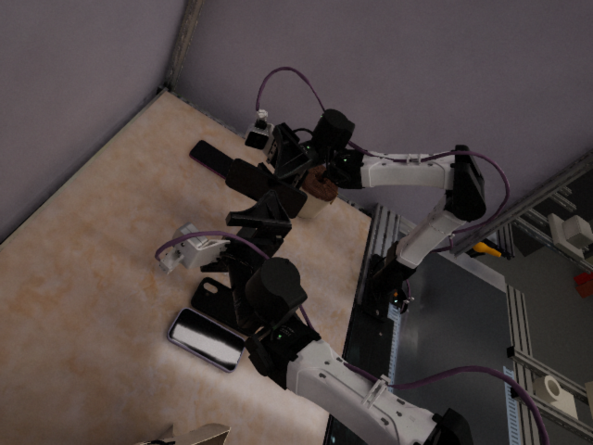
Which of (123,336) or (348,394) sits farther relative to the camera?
(123,336)

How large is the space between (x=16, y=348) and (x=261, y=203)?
46.6cm

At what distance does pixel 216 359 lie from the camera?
0.811 metres

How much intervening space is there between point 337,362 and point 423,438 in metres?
0.129

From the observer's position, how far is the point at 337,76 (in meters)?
1.092

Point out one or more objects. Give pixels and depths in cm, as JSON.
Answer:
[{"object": "black phone", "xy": [220, 348], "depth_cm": 82.7}]

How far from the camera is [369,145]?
121.0 cm

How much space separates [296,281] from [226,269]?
0.603 feet

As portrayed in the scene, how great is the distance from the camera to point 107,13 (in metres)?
0.709

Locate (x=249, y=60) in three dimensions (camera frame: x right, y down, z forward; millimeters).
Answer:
(-126, -436, 1126)

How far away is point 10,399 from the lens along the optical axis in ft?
2.099

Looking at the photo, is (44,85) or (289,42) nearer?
(44,85)

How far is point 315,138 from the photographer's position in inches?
32.89

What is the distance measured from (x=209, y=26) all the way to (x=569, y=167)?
1.002 metres

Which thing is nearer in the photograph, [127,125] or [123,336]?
[123,336]

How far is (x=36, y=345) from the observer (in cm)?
69.4

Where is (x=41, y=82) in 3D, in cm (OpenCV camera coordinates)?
(-39.2, -21.4, 64.1)

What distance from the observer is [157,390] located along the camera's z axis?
2.437 feet
